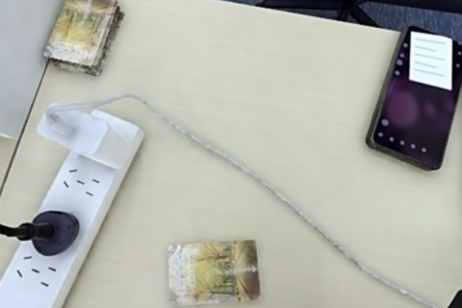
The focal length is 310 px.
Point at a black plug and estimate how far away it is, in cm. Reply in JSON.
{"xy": [54, 239], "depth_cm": 25.1}
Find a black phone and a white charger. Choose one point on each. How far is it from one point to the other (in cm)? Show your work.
Black phone: pixel (423, 58), depth ≈ 33.9 cm
White charger: pixel (76, 127), depth ≈ 22.6 cm
Offset in the image plane ≈ 34.1 cm
Depth offset = 33.9 - 22.6 = 11.3 cm
Straight-line distance = sqrt(offset in the image plane^2 + depth offset^2) = sqrt(34.1^2 + 11.3^2) = 35.9 cm
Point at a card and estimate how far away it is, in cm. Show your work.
Position in the image: (188, 272)
Edge pixels: (168, 276), (258, 269)
Size in pixels = sqrt((258 - 168)^2 + (276 - 269)^2) = 90 px
Actual size ≈ 8.6 cm
Distance = focal length * actual size / size in pixels = 310 * 8.6 / 90 = 29.6 cm
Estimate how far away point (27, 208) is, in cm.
30.3
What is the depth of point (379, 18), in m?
1.218
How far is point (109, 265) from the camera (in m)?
0.292
